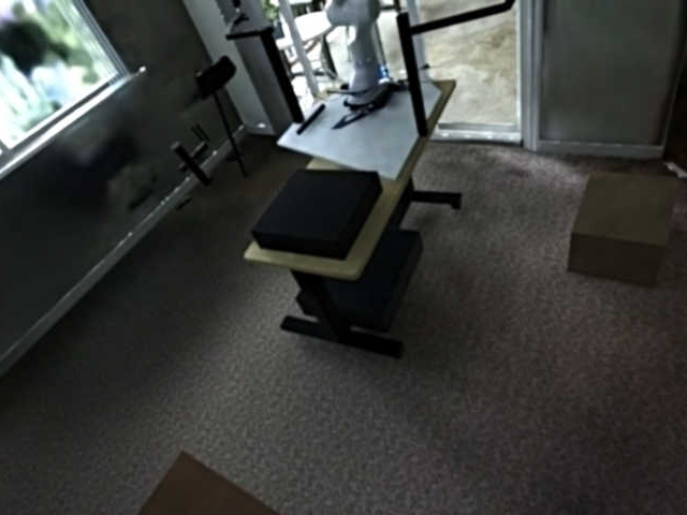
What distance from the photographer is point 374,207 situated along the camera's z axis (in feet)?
5.16

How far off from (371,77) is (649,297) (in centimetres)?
146.4

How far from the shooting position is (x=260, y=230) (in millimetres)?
1520

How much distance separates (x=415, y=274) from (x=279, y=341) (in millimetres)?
750

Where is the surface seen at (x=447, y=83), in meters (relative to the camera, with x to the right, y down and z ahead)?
(0.468, -0.789, 2.021)

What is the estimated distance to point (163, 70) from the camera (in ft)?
10.09

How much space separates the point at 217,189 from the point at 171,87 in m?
0.77

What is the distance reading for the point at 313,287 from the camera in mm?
1695

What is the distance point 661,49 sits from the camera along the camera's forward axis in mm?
1955

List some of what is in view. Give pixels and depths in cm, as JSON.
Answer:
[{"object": "carton", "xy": [633, 226], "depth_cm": 174.9}]

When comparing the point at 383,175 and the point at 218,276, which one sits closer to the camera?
the point at 383,175

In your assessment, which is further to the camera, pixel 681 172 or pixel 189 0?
pixel 189 0

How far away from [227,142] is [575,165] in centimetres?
256.5

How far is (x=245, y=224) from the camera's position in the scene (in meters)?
2.92

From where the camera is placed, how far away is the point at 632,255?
1756 millimetres

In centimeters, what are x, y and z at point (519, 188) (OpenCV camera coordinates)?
(95.1, -37.6, 242.9)

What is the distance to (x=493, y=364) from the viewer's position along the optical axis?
5.877 feet

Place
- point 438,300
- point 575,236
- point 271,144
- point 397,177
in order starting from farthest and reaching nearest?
1. point 271,144
2. point 438,300
3. point 575,236
4. point 397,177
